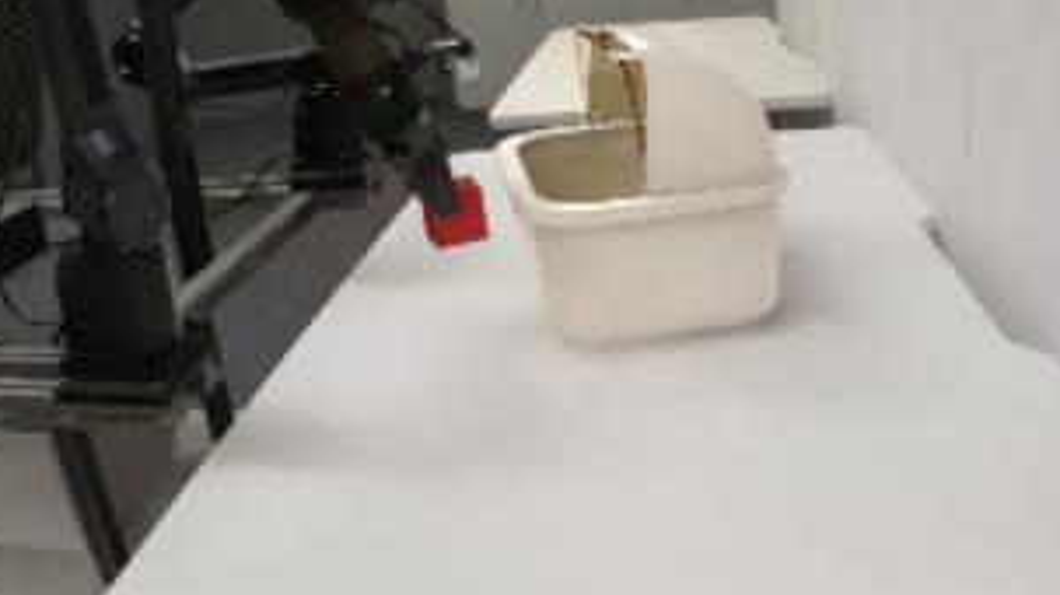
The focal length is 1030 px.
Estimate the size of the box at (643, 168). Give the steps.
Physical size ≈ 31.4 cm
Edge pixels: (621, 24), (670, 335)
Size in the image = √((670 − 621)² + (335 − 24)²) = 315 px
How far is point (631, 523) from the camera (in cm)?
64.4
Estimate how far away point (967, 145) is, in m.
1.074
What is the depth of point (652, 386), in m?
0.837
